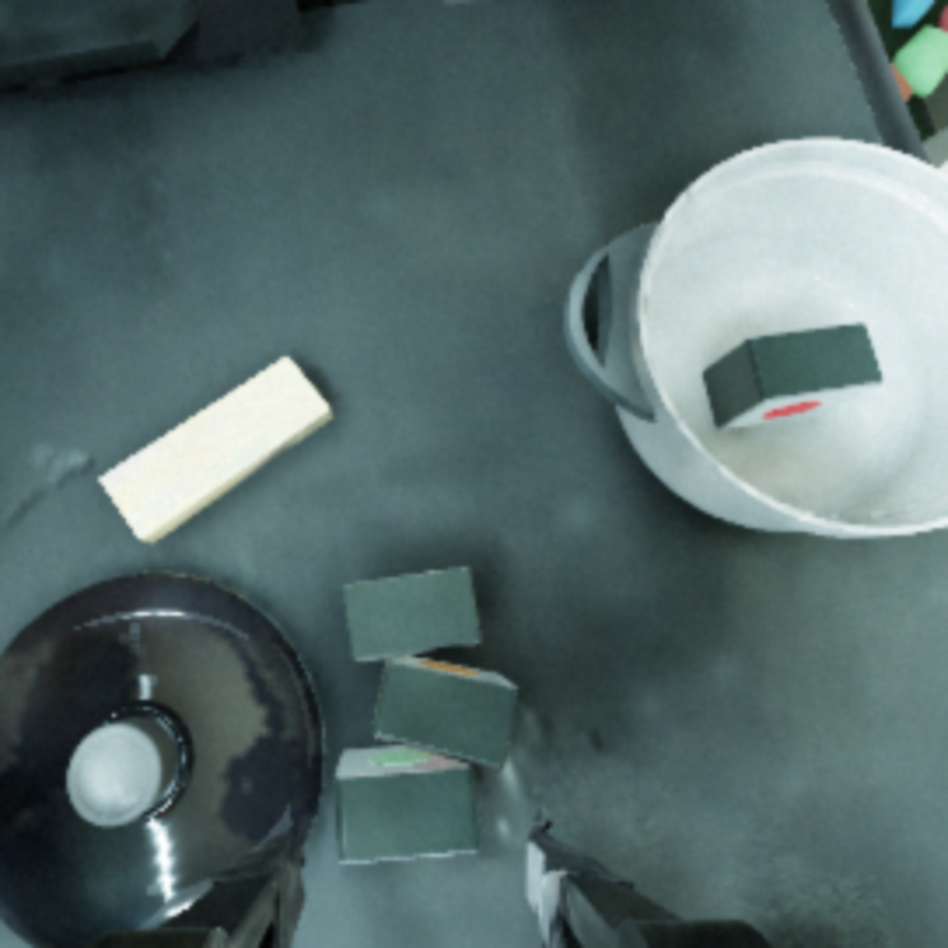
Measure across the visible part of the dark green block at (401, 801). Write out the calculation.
Actual size ≈ 3.7 cm
Opposite edges: (335, 807), (475, 796)
Size in the image = √((475 − 335)² + (807 − 796)²) = 140 px
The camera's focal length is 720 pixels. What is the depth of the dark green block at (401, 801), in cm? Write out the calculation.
Distance from the camera = focal length × actual size / size in the image = 720 × 3.7 / 140 = 19.0 cm
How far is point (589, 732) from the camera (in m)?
0.23
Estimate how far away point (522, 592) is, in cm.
24.0
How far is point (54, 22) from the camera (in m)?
0.24
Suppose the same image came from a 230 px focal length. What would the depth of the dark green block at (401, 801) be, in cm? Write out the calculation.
Distance from the camera = focal length × actual size / size in the image = 230 × 3.7 / 140 = 6.1 cm
